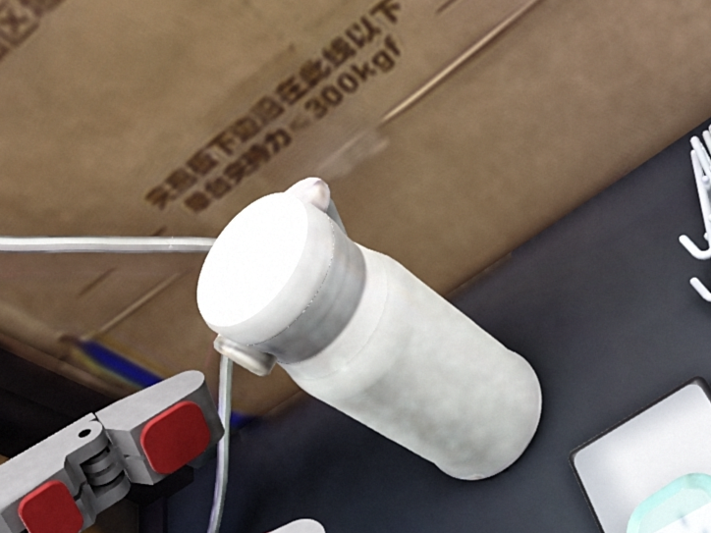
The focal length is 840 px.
The distance from the camera to the white wire hook at pixel [704, 189] is 14 inches.
The white cord at pixel [183, 244] appears at a camera distance of 15 inches.
The image puts the white thermos bottle at pixel [483, 403] at a depth of 15 inches.
The camera is separated from the spot at pixel [418, 68] by 15 inches.
Relative to the camera, the spot at pixel [463, 98] sits at a depth of 15 inches.
By my estimate, the spot at pixel [428, 89] is 15 inches from the camera.
The distance from the camera to the spot at pixel [419, 397] is 14 inches.
The 3D distance between the spot at pixel [674, 24] and the spot at pixel [418, 68] comes to 5 inches.
